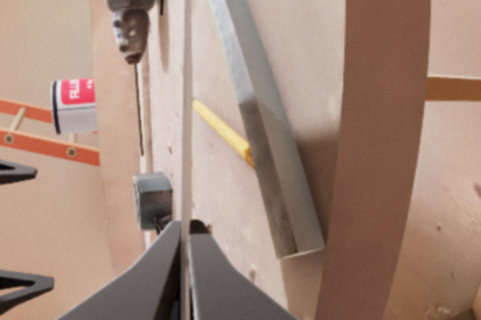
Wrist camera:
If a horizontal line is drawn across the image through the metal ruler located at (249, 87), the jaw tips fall below it.
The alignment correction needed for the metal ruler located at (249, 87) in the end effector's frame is 26 mm right and 15 mm up.
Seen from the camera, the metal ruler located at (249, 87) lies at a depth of 176 mm.
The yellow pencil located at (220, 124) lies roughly 147 mm from the fingertips.
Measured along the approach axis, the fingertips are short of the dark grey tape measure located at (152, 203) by 311 mm.
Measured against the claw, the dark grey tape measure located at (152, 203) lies left.
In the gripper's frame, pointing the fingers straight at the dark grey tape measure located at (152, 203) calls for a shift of 50 mm left and 200 mm down.
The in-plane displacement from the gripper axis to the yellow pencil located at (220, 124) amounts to 17 mm right and 28 mm down.
